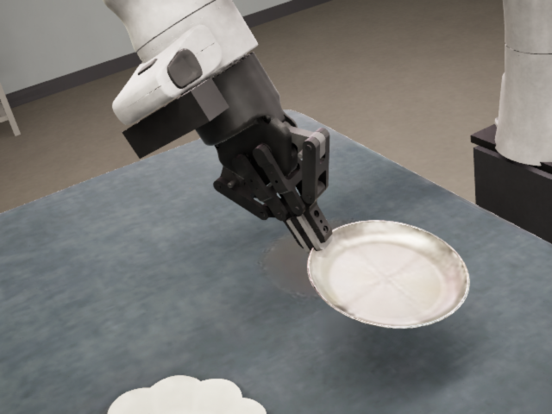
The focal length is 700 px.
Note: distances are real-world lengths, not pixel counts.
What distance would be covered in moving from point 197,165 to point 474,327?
54.6cm

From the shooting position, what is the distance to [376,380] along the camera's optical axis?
2.014ft

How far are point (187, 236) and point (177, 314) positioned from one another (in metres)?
0.158

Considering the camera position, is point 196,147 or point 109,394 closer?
point 109,394

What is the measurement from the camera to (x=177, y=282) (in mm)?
802

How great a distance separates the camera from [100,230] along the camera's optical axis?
0.942 metres

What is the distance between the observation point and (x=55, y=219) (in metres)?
0.995

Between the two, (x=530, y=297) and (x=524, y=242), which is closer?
(x=530, y=297)

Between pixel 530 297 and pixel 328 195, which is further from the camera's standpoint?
pixel 328 195

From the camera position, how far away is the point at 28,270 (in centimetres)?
88.6

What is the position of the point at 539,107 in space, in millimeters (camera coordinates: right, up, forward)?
(320, 121, 848)

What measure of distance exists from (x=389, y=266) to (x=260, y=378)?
15.9 cm

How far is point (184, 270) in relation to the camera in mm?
821

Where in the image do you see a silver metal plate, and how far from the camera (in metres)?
(382, 287), 0.583 metres

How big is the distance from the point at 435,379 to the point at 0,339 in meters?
0.472

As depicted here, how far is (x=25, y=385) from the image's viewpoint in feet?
2.275

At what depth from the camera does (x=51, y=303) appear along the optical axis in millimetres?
812

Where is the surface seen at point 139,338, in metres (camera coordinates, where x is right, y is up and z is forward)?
(-0.142, -0.137, 0.726)
